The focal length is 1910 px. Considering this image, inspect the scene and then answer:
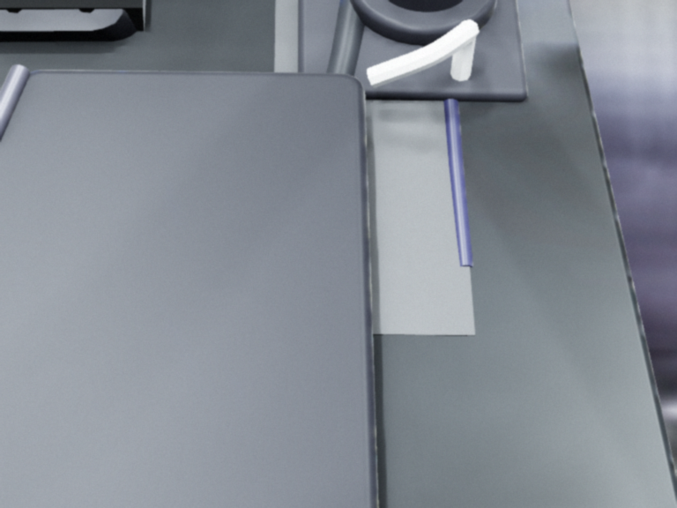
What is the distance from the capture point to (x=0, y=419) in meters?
0.533

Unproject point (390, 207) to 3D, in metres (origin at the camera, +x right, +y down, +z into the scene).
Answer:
(0.017, -0.015, 0.619)

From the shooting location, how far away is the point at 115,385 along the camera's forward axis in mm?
542

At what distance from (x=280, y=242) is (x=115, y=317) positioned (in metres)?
0.058

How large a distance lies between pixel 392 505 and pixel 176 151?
14.2cm

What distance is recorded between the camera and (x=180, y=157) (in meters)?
0.607

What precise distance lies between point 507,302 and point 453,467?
0.220 feet

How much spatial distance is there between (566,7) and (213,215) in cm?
17.7

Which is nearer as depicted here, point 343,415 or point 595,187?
point 343,415

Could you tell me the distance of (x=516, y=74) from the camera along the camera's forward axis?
0.659m

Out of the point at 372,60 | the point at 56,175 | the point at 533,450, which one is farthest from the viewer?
the point at 372,60

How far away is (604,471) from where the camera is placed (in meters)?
0.550

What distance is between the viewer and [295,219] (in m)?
0.590

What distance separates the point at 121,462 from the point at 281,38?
205 mm

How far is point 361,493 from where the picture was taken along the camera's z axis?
52.0 cm

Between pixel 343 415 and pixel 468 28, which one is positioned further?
pixel 468 28

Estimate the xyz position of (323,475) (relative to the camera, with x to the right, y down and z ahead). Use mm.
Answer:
(-4, 61, 523)

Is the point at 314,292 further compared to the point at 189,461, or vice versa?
the point at 314,292

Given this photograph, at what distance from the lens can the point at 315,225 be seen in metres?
0.588

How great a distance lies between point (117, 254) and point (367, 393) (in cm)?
9.1

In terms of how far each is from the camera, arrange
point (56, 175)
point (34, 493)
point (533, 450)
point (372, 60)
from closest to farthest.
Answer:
point (34, 493), point (533, 450), point (56, 175), point (372, 60)

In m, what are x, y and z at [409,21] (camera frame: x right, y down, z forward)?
(0.025, -0.081, 0.664)

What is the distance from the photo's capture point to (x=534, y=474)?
1.799 ft
